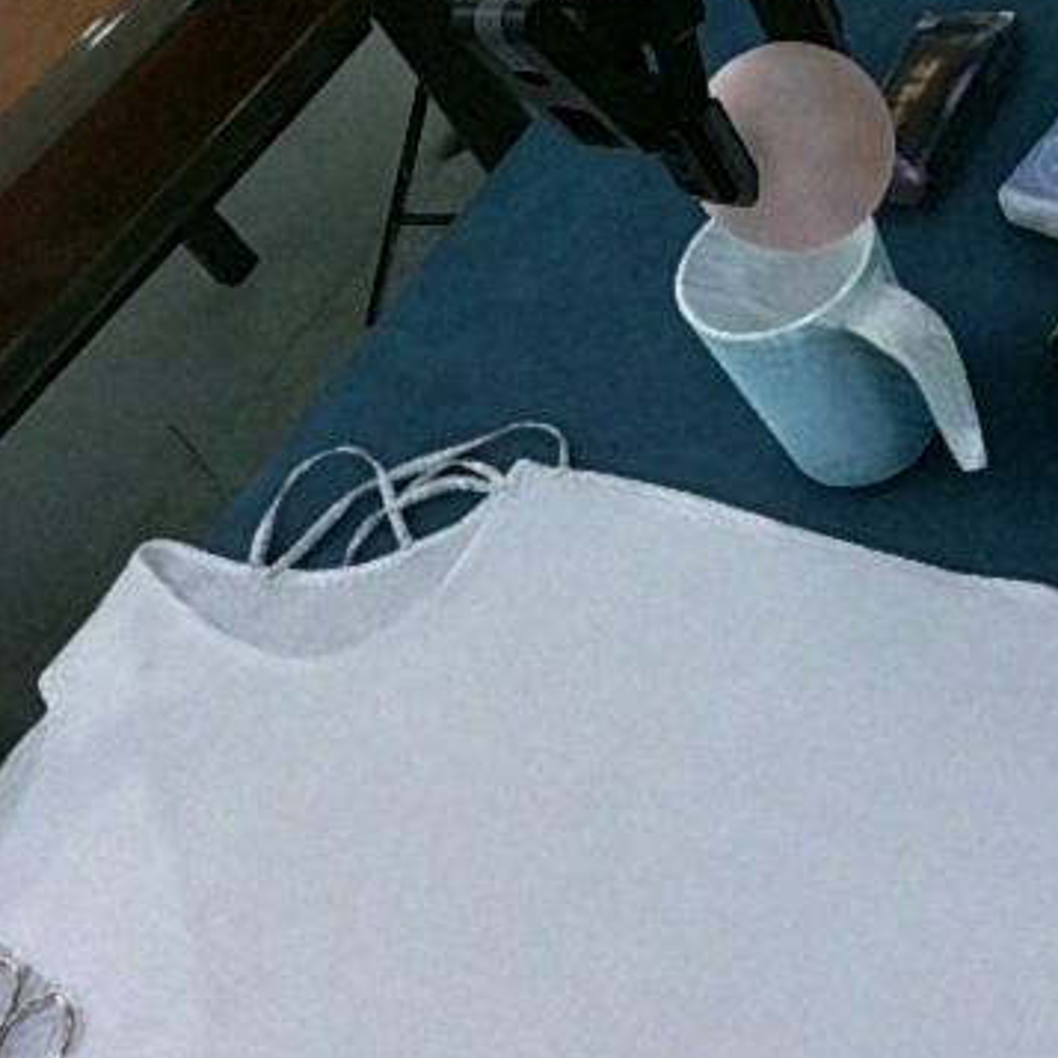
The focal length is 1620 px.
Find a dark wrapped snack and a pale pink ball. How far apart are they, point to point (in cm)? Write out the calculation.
Dark wrapped snack: pixel (946, 105), depth: about 73.4 cm
Pale pink ball: pixel (831, 191), depth: about 45.4 cm
Offset across the image: about 8.9 cm
Depth offset = 73.4 - 45.4 = 28.0 cm
Straight-line distance = sqrt(offset across the image^2 + depth offset^2) = sqrt(8.9^2 + 28.0^2) = 29.4 cm
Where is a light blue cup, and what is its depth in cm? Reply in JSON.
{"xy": [852, 404], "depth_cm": 58.8}
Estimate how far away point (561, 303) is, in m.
0.774
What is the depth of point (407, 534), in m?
0.703
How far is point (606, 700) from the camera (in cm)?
60.9
